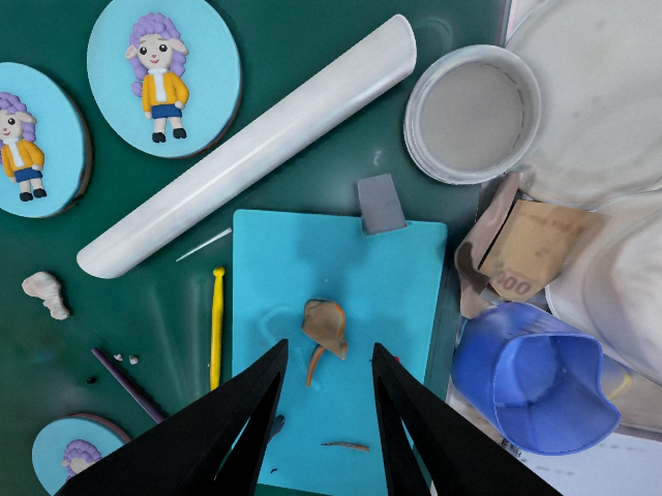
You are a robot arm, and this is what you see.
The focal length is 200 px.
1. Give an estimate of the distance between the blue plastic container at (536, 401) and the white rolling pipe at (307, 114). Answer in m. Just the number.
0.235
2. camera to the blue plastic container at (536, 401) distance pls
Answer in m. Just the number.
0.137
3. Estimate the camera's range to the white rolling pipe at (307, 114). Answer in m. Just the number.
0.101
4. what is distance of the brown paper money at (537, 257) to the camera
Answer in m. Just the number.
0.122
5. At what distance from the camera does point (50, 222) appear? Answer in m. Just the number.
0.147
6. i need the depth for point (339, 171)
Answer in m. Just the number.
0.127
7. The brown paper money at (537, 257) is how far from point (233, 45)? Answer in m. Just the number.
0.222
